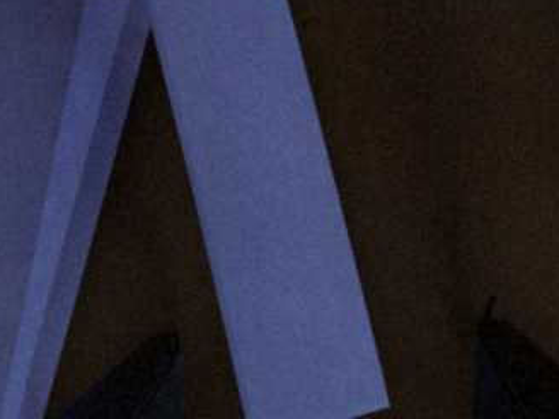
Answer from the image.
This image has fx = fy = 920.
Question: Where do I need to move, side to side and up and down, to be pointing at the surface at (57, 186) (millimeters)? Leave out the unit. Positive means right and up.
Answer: -36, +18

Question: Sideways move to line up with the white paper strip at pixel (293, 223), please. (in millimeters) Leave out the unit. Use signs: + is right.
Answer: -5

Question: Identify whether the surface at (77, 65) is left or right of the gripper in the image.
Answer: left

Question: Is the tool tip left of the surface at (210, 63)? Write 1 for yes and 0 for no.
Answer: 0

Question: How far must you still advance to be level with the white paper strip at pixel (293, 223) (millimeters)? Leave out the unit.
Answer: 13

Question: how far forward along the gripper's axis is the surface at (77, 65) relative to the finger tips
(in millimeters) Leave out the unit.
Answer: 22

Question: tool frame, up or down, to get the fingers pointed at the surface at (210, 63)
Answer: up

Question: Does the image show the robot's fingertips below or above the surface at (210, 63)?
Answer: below

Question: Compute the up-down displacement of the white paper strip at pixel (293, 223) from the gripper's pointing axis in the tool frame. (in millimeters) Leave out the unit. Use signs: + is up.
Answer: +12

